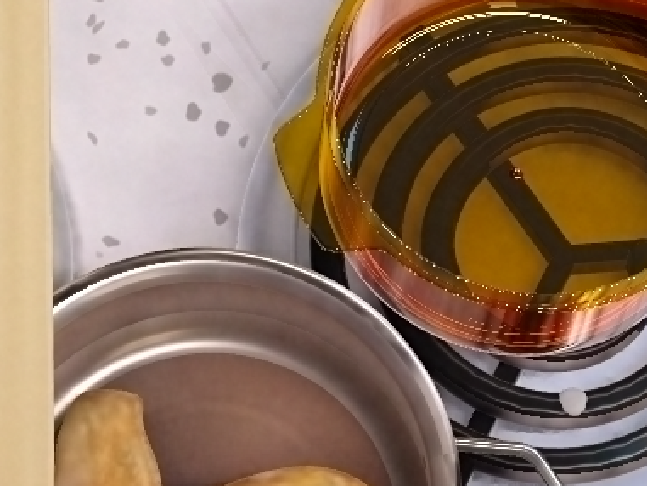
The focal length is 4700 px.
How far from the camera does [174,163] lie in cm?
95.7

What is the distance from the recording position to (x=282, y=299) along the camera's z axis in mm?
909

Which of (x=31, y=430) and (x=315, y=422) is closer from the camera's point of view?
(x=31, y=430)

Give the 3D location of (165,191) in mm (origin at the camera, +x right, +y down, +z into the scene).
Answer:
(-32, -11, 955)

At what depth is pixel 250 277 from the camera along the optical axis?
0.905m

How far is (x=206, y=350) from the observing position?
0.930 m

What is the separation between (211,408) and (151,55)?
0.083 m

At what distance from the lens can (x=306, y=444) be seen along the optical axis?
3.027 ft

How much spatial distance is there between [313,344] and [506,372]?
4.0 cm

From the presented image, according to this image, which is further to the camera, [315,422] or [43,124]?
[315,422]

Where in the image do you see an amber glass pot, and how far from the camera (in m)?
(545, 177), 0.940 m

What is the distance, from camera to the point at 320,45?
970mm

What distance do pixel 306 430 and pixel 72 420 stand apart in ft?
0.152

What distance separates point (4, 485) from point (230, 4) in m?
0.521

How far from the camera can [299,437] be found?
0.923 meters

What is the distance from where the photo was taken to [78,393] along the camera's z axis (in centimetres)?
92.8

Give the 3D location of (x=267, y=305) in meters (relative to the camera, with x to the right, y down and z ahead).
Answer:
(-0.011, 0.012, 0.916)
